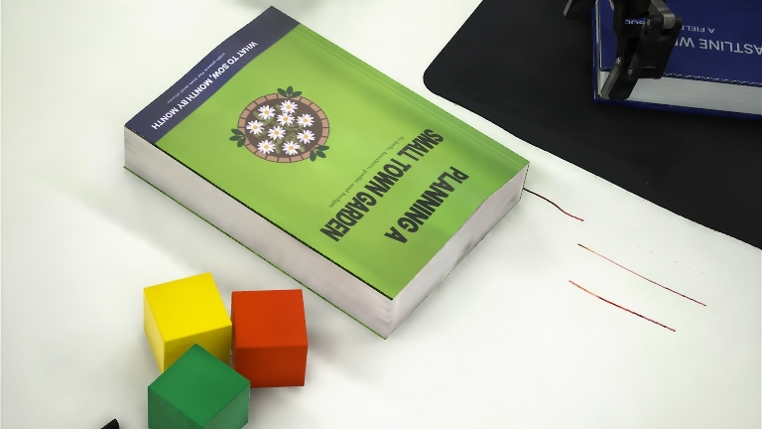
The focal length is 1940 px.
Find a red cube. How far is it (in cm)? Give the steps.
Pixel: (284, 350)
Opposite edges: (267, 290), (270, 387)
Apparent span = √((270 - 267)² + (387 - 290)²) = 97 px
Real span ≈ 6.9 cm
Depth = focal length · real span / apparent span = 1940 · 6.9 / 97 = 138.0 cm
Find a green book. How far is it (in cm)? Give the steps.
Pixel: (376, 225)
Opposite edges: (187, 72), (465, 256)
Apparent span = √((465 - 187)² + (256 - 72)²) = 333 px
Real span ≈ 26.1 cm
Depth = focal length · real span / apparent span = 1940 · 26.1 / 333 = 152.1 cm
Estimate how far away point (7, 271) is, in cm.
142.1
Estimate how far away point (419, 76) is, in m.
1.59
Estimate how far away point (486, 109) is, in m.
1.57
